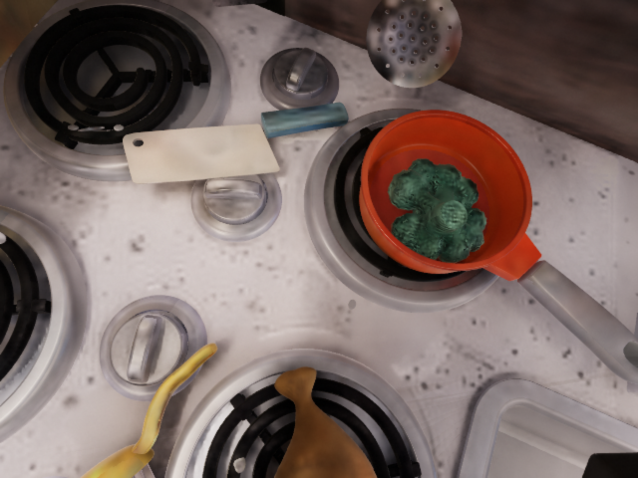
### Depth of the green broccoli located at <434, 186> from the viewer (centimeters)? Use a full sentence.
The z-distance from the camera to the green broccoli located at <434, 186> is 20.6 centimeters.

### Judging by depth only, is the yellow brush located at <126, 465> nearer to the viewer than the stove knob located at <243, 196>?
yes

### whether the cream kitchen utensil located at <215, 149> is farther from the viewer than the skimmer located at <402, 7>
yes

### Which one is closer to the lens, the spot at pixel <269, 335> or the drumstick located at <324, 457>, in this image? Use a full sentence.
Of the spot at pixel <269, 335> and the drumstick located at <324, 457>, the camera is closer to the drumstick located at <324, 457>.

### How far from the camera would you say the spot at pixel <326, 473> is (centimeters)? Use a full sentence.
The spot at pixel <326, 473> is at a depth of 15.2 centimeters.

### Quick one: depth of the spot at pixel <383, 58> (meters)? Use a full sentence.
The spot at pixel <383, 58> has a depth from the camera of 0.198 meters.

